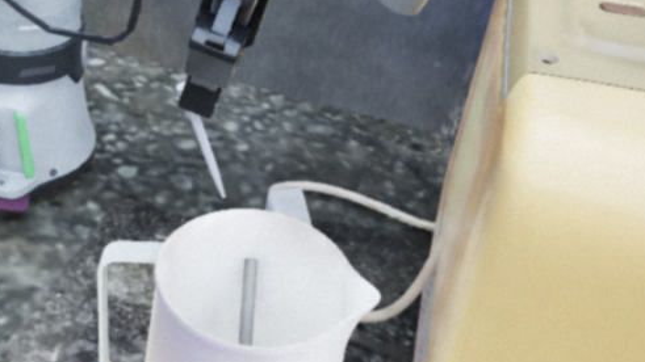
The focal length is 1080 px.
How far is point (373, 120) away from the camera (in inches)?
48.35

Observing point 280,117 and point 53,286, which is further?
point 280,117

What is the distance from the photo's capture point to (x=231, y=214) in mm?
758

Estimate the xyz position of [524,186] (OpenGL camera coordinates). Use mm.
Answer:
(122, -3, -655)

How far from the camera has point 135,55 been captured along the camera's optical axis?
49.38 inches

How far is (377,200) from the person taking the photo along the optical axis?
111.7cm

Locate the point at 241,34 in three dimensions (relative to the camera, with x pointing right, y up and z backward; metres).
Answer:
(-0.043, 0.077, -0.560)

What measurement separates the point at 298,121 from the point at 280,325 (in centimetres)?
42.3

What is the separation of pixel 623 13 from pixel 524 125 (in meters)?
0.14

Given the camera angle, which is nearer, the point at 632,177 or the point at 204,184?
the point at 632,177

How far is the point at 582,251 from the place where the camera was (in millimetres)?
661

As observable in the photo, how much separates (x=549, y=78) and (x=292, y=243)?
216 mm

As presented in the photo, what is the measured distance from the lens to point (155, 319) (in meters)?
0.71

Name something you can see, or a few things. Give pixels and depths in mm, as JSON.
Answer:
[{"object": "thin white tapered rod", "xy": [202, 143], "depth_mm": 675}, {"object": "grey rod", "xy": [248, 269], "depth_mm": 777}, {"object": "white cable", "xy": [413, 293], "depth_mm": 905}]

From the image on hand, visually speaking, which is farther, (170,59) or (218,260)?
(170,59)

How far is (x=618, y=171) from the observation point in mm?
646

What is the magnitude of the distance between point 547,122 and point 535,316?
0.13 m

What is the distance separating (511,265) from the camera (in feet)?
2.23
